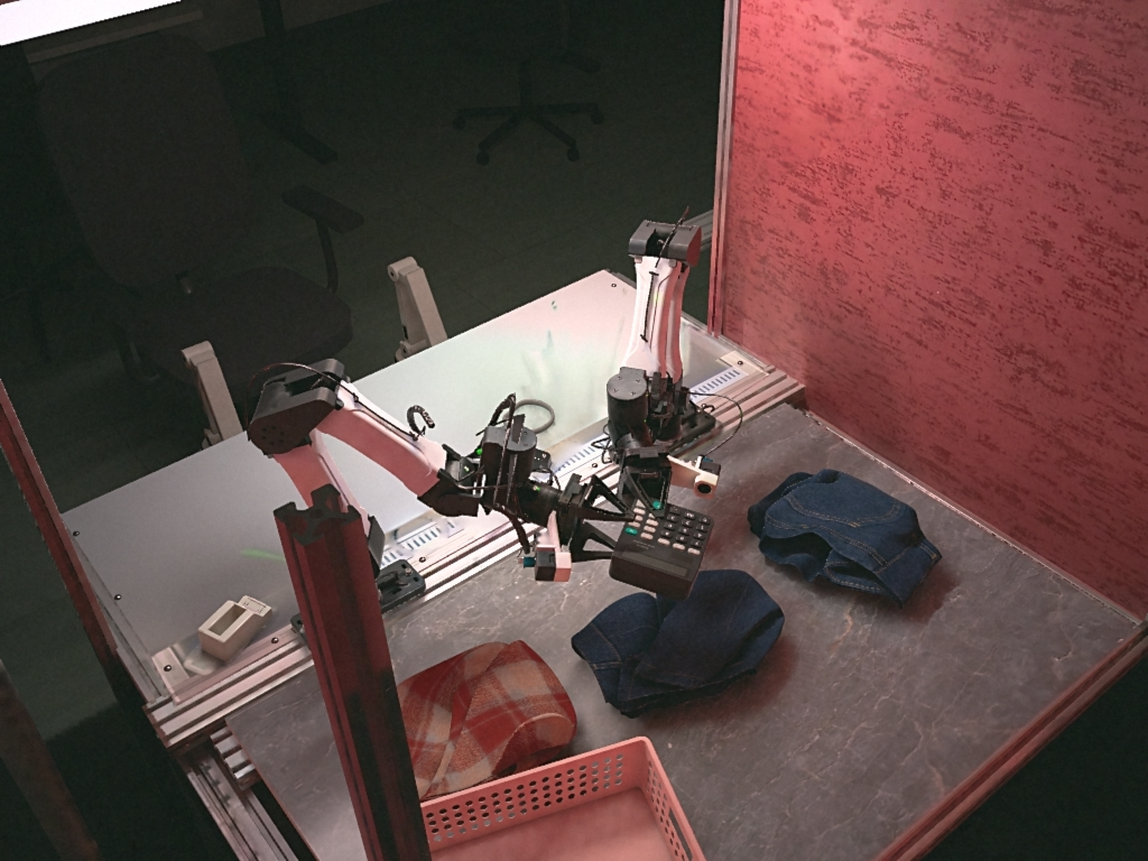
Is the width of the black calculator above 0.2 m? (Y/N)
N
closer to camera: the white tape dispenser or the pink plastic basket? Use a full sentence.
Checking the white tape dispenser against the pink plastic basket, the one with less depth is the pink plastic basket.
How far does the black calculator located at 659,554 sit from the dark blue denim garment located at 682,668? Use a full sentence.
distance from the dark blue denim garment located at 682,668 to the black calculator located at 659,554 is roughly 0.17 m
